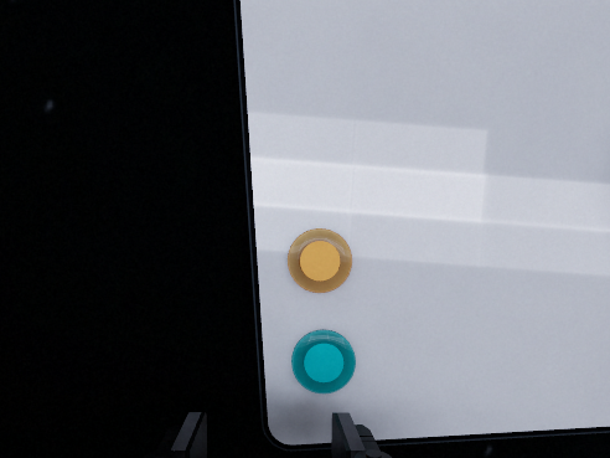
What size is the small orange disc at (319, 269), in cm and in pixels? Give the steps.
Physical span ~ 2.9 cm
Opposite edges: (319, 228), (319, 292)
Span in pixels = 292 - 228 = 64 px
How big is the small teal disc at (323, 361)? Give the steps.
Physical span ~ 3.0 cm
Opposite edges: (323, 329), (323, 393)
Span in pixels = 393 - 329 = 64 px
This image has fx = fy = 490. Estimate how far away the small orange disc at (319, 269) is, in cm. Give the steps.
Distance = focal length * physical span / span in pixels = 490 * 2.9 / 64 = 22.2 cm
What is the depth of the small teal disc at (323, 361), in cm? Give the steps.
Distance = focal length * physical span / span in pixels = 490 * 3.0 / 64 = 23.0 cm
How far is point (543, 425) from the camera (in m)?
0.23
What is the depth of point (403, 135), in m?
0.22
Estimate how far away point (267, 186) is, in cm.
22.5
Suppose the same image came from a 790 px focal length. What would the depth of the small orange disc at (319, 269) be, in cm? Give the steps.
Distance = focal length * physical span / span in pixels = 790 * 2.9 / 64 = 35.8 cm
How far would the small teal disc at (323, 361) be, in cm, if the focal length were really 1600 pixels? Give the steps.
Distance = focal length * physical span / span in pixels = 1600 * 3.0 / 64 = 75.0 cm
